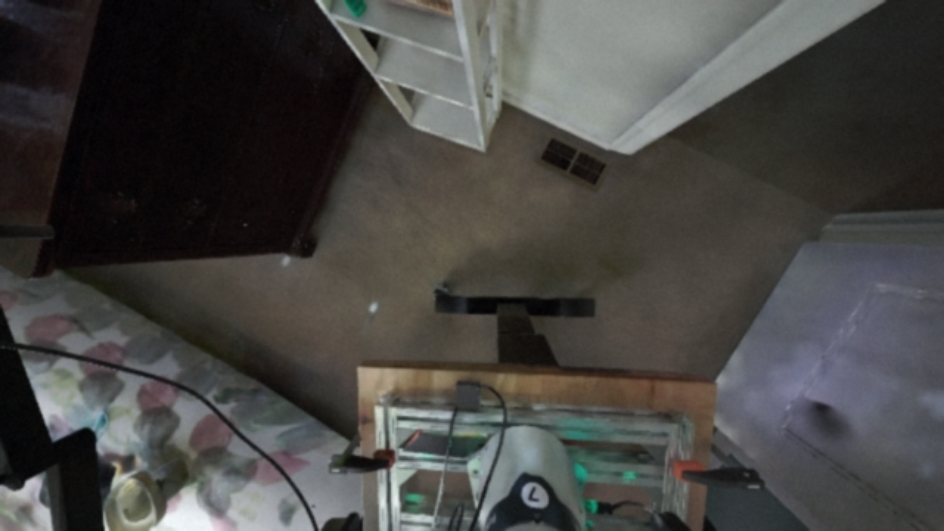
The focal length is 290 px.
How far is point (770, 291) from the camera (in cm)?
111.6
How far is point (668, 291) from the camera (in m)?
1.158
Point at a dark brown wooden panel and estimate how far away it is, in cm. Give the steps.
Pixel: (264, 148)
Opposite edges: (252, 118), (297, 134)
Span in pixels = √((297 - 252)² + (134 - 118)²) = 48 px
Actual span ≈ 14.9 cm
Depth = focal length · actual span / span in pixels = 290 · 14.9 / 48 = 90.0 cm
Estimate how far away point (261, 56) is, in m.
0.734
